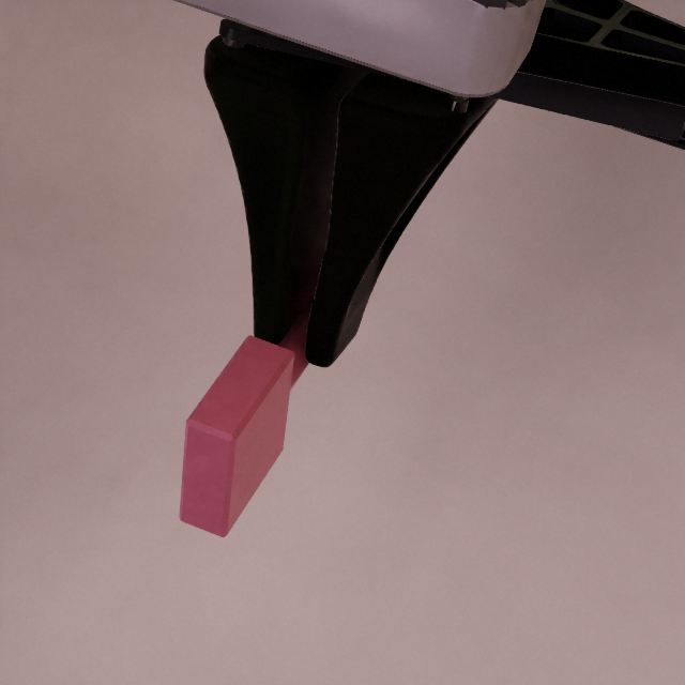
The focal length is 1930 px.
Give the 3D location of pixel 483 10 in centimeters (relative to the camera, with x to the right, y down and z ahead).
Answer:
(2.1, -5.0, 29.2)

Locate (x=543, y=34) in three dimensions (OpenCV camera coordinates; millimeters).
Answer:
(38, -58, 362)

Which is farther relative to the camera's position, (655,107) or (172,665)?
(172,665)

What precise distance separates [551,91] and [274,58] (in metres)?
0.06

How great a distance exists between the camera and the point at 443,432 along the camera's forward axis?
0.58 m

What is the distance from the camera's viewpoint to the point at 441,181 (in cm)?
64.5

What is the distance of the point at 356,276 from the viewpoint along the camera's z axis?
0.40m

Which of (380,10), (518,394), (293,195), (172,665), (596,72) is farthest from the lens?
(518,394)

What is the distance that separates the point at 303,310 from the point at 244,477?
4.8 centimetres

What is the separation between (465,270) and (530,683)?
15.0 cm

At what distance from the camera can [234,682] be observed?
52.0cm

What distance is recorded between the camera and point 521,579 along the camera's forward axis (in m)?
0.55

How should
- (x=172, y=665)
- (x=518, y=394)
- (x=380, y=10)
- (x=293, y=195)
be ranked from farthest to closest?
(x=518, y=394) > (x=172, y=665) > (x=293, y=195) > (x=380, y=10)

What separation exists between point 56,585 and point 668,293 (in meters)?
0.22

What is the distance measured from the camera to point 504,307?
0.61 meters

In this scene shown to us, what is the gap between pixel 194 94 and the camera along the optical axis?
66.1cm

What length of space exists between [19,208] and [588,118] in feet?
0.95

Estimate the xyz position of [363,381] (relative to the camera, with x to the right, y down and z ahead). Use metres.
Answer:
(0.006, 0.012, 0.589)

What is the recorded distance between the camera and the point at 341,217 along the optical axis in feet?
1.29

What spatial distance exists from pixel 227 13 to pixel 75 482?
26.8 cm

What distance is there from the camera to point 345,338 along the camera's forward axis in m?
0.42
